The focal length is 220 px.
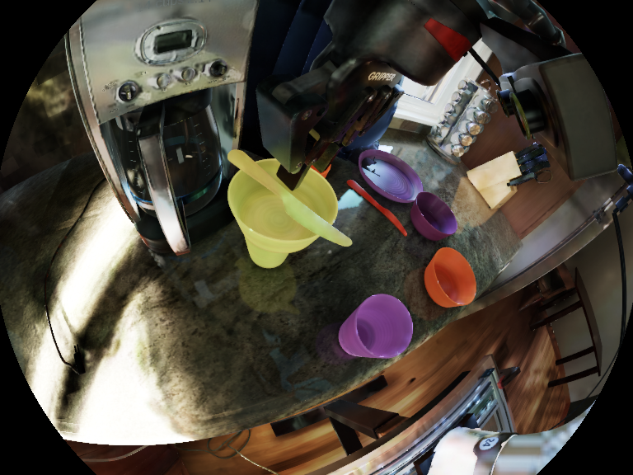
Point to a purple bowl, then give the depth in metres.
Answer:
(426,214), 0.494 metres

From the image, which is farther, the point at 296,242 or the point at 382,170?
the point at 382,170

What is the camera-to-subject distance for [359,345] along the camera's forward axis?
216 millimetres

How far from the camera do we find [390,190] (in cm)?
50.4

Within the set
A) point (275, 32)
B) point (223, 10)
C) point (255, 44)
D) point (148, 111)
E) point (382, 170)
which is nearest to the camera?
point (223, 10)

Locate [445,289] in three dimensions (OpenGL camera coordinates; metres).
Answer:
(0.257, -0.102, -0.385)

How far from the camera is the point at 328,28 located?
327 mm

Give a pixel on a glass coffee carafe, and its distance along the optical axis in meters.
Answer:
(175, 148), 0.202 meters

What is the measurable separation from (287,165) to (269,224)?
0.470 feet

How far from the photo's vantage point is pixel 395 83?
0.13 meters

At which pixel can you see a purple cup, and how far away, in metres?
(364, 336), 0.297 metres

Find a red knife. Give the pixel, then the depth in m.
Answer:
(375, 204), 0.455 m

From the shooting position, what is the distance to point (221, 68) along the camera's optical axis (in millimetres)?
148

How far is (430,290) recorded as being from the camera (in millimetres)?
355

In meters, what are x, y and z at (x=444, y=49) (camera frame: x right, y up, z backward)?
(0.057, 0.083, -0.062)

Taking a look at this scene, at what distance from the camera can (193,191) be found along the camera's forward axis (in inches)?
10.17

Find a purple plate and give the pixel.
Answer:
(402, 183)

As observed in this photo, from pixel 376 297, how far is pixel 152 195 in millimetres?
265

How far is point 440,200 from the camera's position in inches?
18.63

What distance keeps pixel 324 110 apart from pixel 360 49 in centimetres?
3.4

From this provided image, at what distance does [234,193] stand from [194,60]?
14.6cm

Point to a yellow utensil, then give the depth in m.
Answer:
(245, 165), 0.230 m

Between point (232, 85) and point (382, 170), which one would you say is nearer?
point (232, 85)
